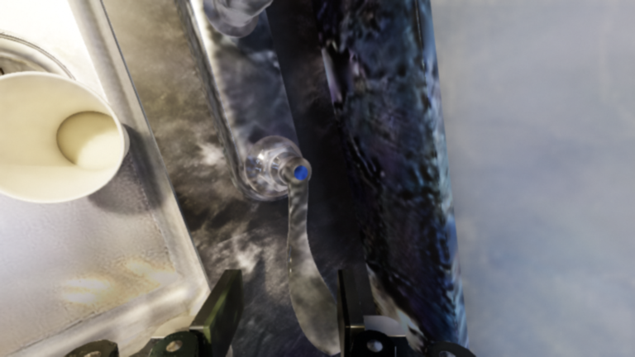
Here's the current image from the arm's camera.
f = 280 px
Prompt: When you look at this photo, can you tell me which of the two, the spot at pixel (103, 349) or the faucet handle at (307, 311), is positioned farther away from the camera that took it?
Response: The faucet handle at (307, 311)

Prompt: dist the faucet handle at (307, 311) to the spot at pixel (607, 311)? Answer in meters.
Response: 0.14 meters

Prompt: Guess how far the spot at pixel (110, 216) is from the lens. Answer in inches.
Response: 12 inches

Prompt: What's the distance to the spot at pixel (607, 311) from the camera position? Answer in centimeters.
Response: 13 centimeters

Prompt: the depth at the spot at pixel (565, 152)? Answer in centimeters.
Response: 12 centimeters

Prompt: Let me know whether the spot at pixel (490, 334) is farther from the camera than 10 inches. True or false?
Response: False

